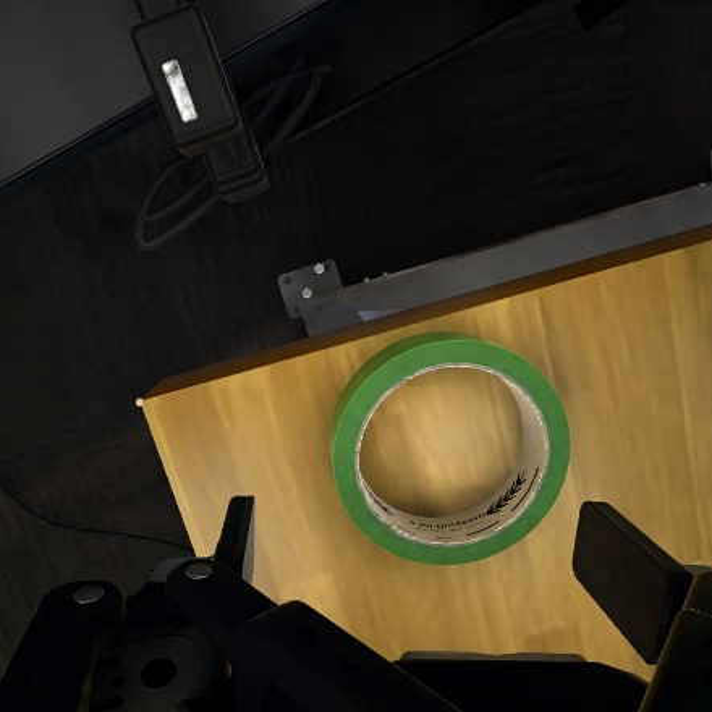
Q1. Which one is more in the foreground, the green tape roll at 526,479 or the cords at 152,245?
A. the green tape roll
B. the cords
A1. A

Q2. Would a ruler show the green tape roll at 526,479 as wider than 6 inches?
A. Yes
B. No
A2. B

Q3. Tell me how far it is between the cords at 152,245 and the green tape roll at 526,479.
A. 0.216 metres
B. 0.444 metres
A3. A

